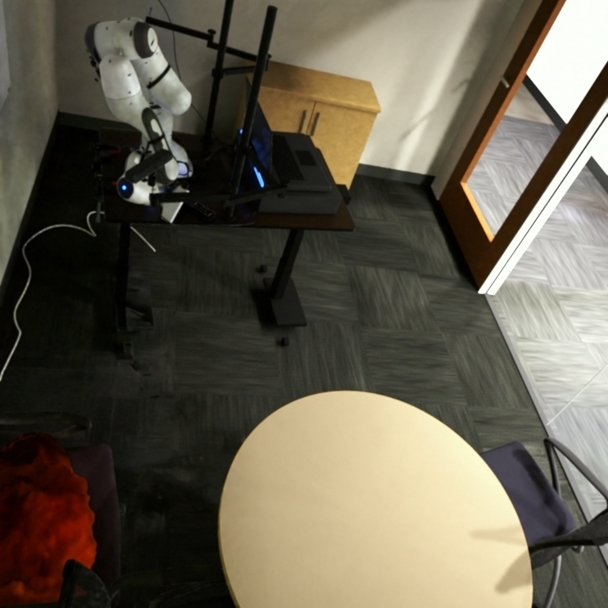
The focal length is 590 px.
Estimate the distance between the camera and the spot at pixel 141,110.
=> 1.84 meters.
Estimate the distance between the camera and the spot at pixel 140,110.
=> 1.84 meters.
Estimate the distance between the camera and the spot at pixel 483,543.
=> 1.73 meters.
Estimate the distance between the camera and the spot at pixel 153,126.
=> 1.88 meters.
